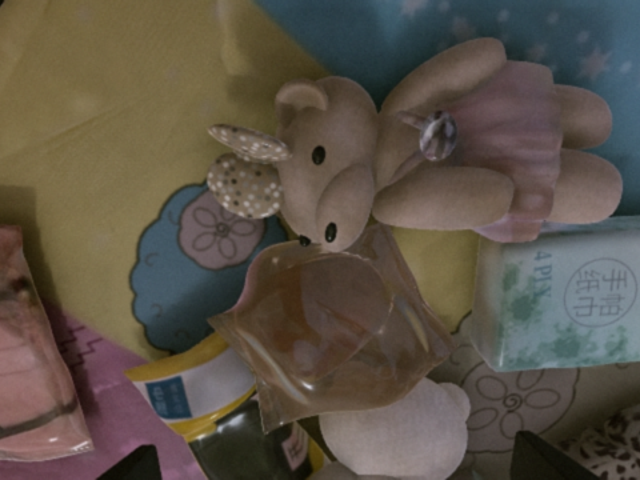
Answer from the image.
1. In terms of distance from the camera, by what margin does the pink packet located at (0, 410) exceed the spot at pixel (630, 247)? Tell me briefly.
Just about 3.7 cm.
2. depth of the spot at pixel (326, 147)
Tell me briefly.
13.5 cm or so.
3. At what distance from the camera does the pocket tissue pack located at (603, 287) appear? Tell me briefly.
Close to 15.6 cm.
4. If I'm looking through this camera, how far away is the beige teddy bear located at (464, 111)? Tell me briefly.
13.8 cm.
